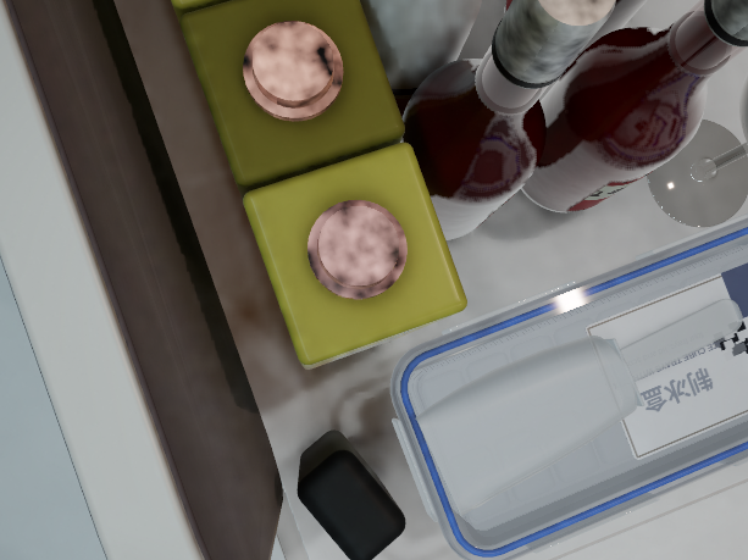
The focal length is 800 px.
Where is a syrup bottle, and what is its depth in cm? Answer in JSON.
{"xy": [466, 118], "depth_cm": 37.8}
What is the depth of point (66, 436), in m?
0.18
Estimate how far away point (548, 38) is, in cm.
27.7
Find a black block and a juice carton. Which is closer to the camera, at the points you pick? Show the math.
Black block: at (354, 522), depth ≈ 38.2 cm
Juice carton: at (361, 216), depth ≈ 29.8 cm
Depths: 29.8 < 38.2
Answer: juice carton
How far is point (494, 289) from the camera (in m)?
0.56
